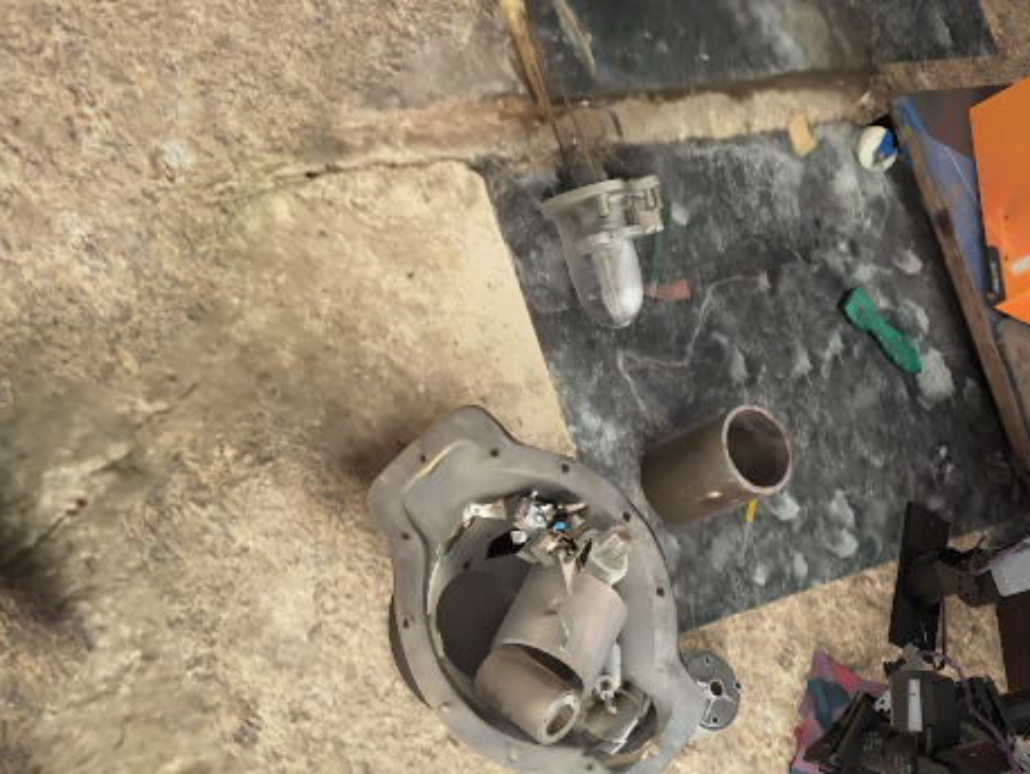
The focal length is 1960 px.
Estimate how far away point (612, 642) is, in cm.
209.0
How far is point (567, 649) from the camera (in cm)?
203.6
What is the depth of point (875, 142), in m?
2.80
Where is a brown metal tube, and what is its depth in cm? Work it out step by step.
Position in the image: (736, 451)
Edge pixels: (645, 496), (786, 436)
Span in pixels = √((786 − 645)² + (496 − 436)²) = 153 px
Physical span ≈ 18.8 cm
Depth = focal length × physical span / span in pixels = 1960 × 18.8 / 153 = 240.8 cm
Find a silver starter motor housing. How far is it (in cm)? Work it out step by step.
Position in the image: (601, 268)
Edge pixels: (596, 182), (639, 310)
Span in pixels = √((639 − 596)² + (310 − 182)²) = 135 px
Physical span ≈ 16.5 cm
Depth = focal length × physical span / span in pixels = 1960 × 16.5 / 135 = 239.6 cm
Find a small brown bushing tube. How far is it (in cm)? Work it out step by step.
Position in the image: (509, 682)
Edge pixels: (483, 660), (572, 726)
Span in pixels = √((572 − 483)² + (726 − 660)²) = 111 px
Physical span ≈ 11.4 cm
Depth = focal length × physical span / span in pixels = 1960 × 11.4 / 111 = 201.3 cm
